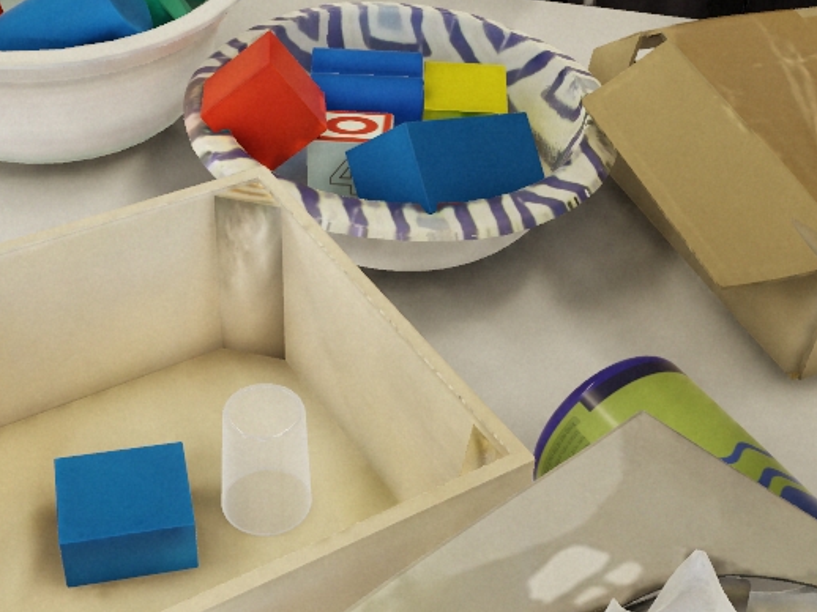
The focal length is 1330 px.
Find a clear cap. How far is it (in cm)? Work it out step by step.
Pixel: (264, 466)
Endpoints: (267, 383), (267, 535)
Size in the image = 535 - 383 = 152 px
True size ~ 4.1 cm
Distance = focal length * true size / size in the image = 1330 * 4.1 / 152 = 35.9 cm
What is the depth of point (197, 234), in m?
0.370
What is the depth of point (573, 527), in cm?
19.1
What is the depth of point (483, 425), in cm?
30.3
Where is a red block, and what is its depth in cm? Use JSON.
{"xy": [283, 100], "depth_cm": 42.0}
